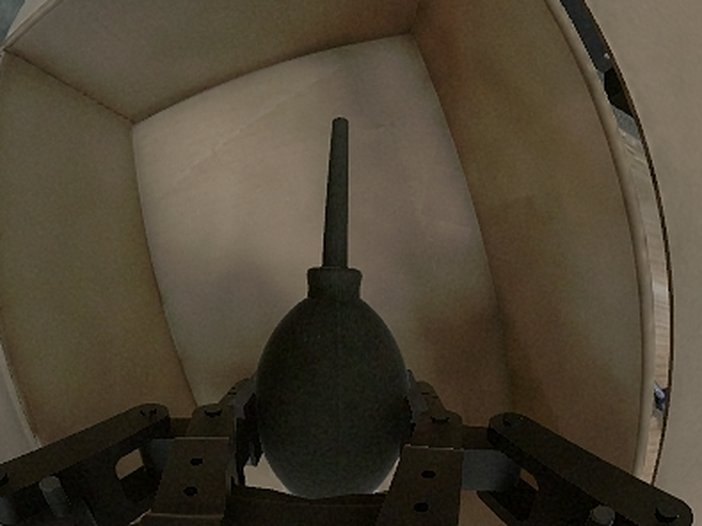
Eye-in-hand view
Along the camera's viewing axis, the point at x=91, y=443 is 5.3 centimetres out.
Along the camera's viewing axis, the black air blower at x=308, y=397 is 8.4 centimetres out.
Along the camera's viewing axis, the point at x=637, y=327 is 7.2 centimetres out.
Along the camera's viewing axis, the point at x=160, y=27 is 11.7 centimetres out.
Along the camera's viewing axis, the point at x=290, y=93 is 18.9 centimetres out.
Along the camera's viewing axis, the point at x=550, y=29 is 7.0 centimetres out.
